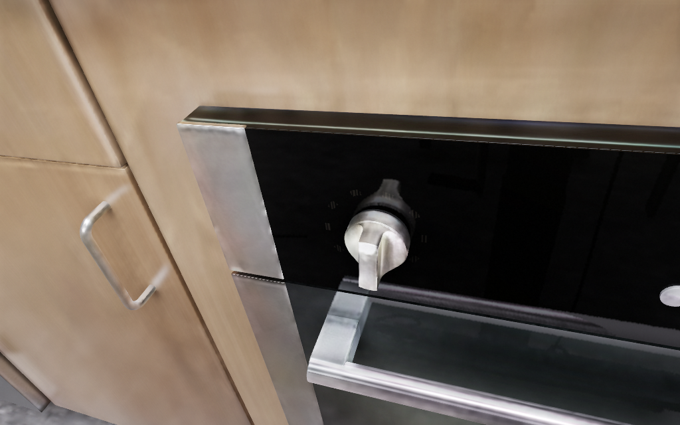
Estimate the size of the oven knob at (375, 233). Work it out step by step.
Actual size ≈ 3.9 cm
Opposite edges: (367, 209), (388, 271)
Size in the image = √((388 - 367)² + (271 - 209)²) = 65 px
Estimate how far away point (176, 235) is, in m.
0.36
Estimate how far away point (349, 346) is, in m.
0.30
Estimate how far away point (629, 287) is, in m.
0.22
